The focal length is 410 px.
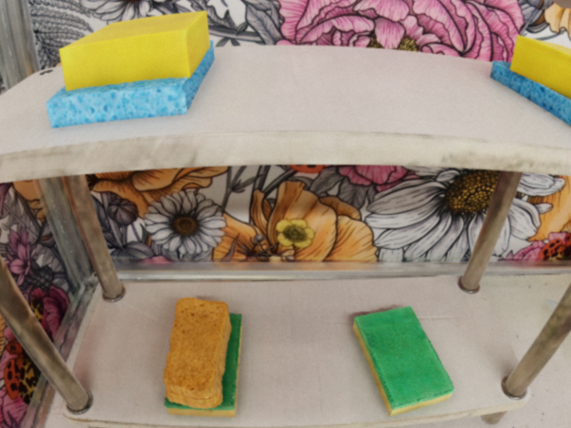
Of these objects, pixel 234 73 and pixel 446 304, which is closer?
pixel 234 73

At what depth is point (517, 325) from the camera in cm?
51.4

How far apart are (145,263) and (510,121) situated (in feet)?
1.937

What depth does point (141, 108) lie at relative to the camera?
0.190m

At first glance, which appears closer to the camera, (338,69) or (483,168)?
(483,168)

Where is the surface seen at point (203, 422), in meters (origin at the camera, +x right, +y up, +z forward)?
(-0.077, -0.193, 0.338)

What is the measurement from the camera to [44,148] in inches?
6.73

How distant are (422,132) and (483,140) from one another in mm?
31

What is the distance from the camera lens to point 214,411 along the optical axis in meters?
0.338

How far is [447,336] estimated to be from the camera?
42.3 cm

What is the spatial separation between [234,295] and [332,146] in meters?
0.334

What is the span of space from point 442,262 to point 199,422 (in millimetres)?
481

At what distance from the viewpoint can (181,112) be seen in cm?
19.3

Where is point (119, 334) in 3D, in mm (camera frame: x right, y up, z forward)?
(-189, -134, 422)

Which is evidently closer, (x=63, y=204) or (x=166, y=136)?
(x=166, y=136)

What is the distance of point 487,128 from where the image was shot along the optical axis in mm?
191

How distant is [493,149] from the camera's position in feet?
0.593
